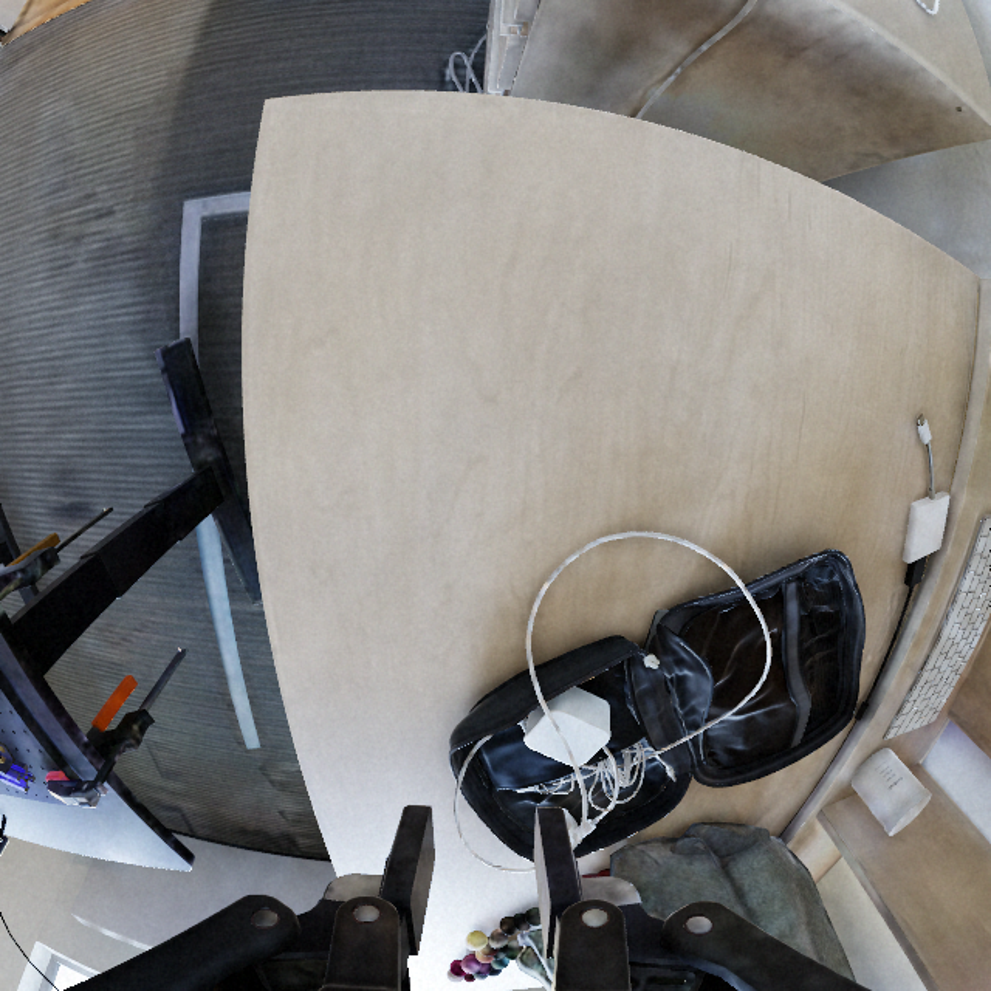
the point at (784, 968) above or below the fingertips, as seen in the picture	Below.
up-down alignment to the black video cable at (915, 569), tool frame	Up by 1.1 inches.
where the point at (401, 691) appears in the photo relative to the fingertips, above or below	Above.
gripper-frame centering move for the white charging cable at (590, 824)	Right by 3.1 inches and down by 6.8 inches.
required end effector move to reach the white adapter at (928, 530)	Right by 14.8 inches, up by 2.5 inches and forward by 7.5 inches.
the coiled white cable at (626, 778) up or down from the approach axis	Down.
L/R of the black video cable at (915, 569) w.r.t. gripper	Right.
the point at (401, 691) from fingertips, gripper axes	Left by 2.3 inches, down by 1.4 inches and forward by 7.4 inches.
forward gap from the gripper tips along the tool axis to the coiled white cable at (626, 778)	7.8 inches.
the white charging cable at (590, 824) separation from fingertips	11.4 inches.
